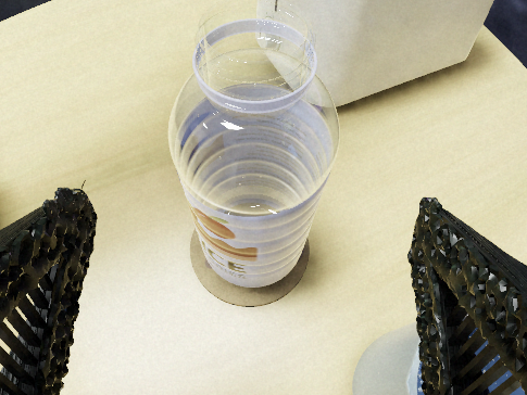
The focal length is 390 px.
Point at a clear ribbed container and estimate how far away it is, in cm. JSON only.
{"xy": [262, 154], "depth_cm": 13.4}
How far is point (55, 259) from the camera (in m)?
0.08
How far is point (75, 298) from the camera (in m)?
0.09
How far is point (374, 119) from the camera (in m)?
0.36
